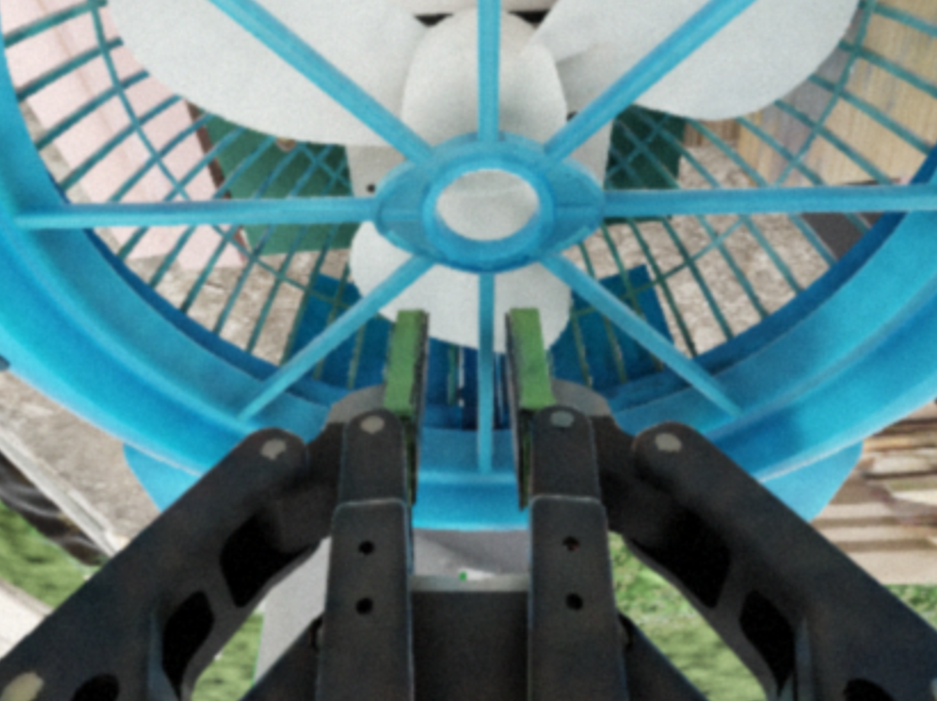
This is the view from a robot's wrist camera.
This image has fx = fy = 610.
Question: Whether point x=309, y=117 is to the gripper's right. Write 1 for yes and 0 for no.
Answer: 0

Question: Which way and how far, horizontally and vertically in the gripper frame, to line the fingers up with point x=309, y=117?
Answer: 4.0 cm to the left, 5.6 cm up.

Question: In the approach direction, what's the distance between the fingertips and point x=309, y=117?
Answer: 2.0 cm.

